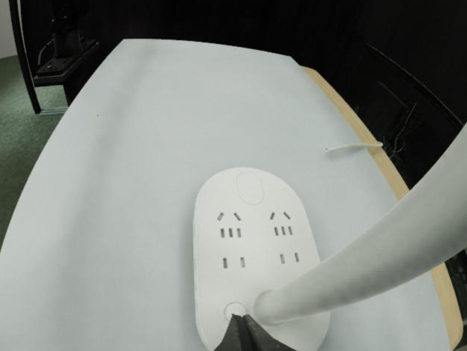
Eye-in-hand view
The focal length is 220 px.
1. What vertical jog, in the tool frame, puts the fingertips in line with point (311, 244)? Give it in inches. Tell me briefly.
Go 0.5 inches down.
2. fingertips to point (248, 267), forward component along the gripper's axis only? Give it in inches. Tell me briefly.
1.9 inches or so.
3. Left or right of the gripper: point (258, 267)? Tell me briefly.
Going by the photo, right.
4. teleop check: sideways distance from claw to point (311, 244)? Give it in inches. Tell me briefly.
That's 2.5 inches to the right.
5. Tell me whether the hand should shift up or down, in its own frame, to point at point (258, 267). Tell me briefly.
Shift down.
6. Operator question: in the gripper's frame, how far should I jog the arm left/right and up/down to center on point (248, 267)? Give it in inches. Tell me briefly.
Go 0.4 inches to the right and 0.5 inches down.
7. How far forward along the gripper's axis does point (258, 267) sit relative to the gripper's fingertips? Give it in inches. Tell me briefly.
Still 1.9 inches.
